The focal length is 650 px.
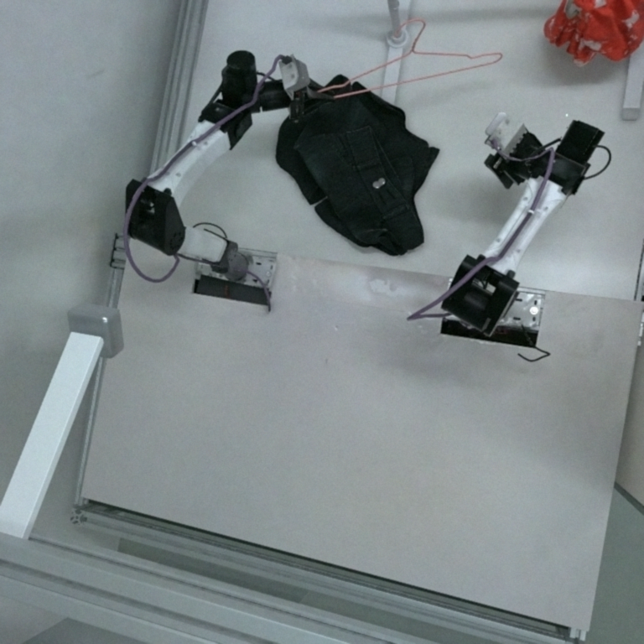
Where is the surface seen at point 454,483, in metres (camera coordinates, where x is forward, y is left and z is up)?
(1.403, -0.289, -0.351)

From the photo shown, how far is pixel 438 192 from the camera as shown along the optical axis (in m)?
1.468

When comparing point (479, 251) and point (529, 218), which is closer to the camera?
point (529, 218)

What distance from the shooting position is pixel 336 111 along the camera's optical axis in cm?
146.6

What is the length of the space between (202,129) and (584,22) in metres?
0.714

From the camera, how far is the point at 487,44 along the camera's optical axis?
4.813 ft

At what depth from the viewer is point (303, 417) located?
1.502 m

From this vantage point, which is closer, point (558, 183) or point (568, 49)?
point (558, 183)

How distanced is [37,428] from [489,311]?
0.688 metres

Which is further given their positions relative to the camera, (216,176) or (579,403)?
(216,176)

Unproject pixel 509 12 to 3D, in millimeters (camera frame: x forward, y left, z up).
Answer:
(1460, -424, 699)

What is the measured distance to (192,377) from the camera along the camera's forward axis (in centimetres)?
158.2

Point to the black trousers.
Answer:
(370, 208)

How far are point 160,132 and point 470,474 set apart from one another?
3.833 ft

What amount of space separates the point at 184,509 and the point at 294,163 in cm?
87.2

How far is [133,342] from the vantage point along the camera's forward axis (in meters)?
1.631

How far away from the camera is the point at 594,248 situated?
1.373 metres

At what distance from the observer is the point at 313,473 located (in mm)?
1486
